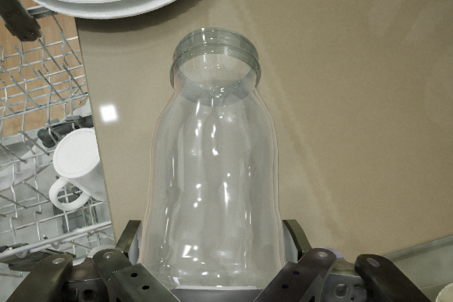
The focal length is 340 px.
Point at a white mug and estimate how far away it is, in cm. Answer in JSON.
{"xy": [84, 157], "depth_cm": 48.6}
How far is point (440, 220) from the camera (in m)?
0.22
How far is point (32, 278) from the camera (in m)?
0.13
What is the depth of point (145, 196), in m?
0.24
